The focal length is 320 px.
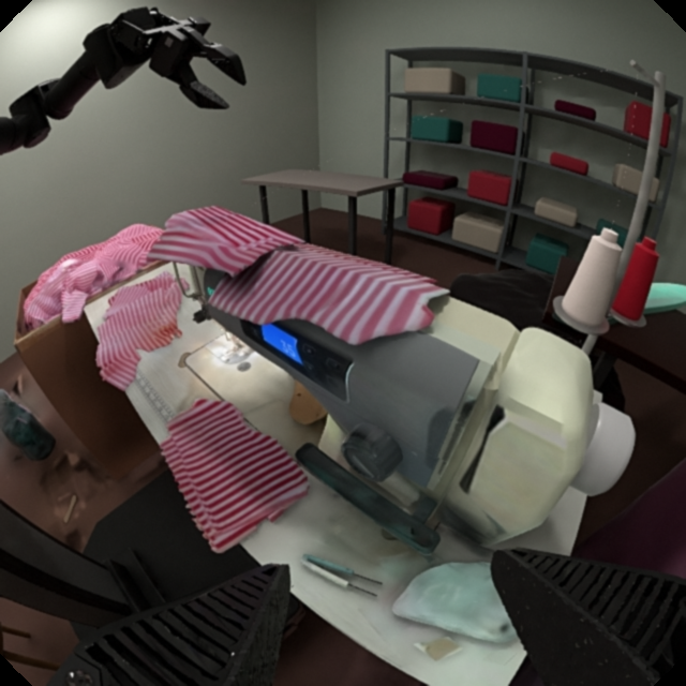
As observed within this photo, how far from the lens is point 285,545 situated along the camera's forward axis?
0.309 m

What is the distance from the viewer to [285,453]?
15.95 inches

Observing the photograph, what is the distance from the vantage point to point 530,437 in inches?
7.37

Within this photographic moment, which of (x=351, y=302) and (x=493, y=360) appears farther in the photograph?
(x=351, y=302)

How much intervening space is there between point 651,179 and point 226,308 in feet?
1.776

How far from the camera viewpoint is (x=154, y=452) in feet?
3.876

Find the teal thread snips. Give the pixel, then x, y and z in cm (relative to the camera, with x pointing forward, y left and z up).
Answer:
(342, 569), at (27.8, 0.1, -23.9)

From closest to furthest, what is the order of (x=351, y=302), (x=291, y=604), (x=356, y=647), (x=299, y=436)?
(x=351, y=302)
(x=299, y=436)
(x=291, y=604)
(x=356, y=647)

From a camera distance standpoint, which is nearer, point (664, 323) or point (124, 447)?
point (664, 323)

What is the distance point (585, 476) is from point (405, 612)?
0.210 m

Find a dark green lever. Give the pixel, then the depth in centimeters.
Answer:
(366, 502), 28.9 centimeters

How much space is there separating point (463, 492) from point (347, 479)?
0.118 metres

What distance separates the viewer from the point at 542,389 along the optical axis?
0.186 meters

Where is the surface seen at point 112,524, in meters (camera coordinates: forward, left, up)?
(0.660, 0.683, -0.538)

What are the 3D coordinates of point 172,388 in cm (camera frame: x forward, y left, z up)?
(50.1, 30.0, -8.0)

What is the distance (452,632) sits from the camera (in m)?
0.219

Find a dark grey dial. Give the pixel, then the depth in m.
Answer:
[369, 450], 0.261 m

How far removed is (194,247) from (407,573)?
452 mm

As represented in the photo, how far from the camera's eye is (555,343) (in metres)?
0.214

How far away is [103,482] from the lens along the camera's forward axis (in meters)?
1.029
